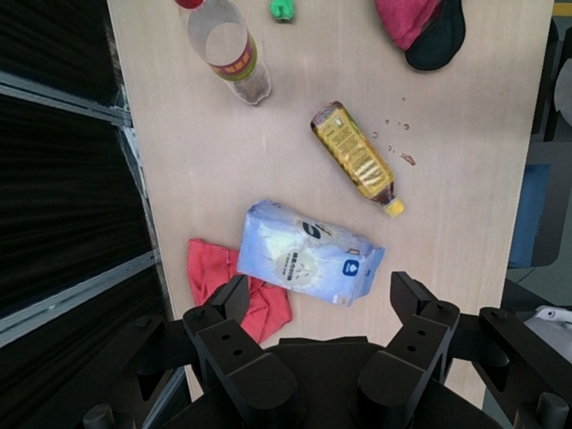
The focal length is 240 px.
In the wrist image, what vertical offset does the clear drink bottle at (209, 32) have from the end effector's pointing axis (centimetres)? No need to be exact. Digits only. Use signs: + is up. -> 19
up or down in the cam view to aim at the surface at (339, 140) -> up
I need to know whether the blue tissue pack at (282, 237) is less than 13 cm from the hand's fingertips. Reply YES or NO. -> NO
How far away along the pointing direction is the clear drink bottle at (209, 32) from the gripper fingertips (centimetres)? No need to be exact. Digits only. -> 12
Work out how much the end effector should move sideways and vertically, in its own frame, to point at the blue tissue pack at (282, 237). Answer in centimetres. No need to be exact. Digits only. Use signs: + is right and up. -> [-5, -3]
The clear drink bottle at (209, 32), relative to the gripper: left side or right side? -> left
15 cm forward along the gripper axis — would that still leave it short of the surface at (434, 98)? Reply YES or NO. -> YES
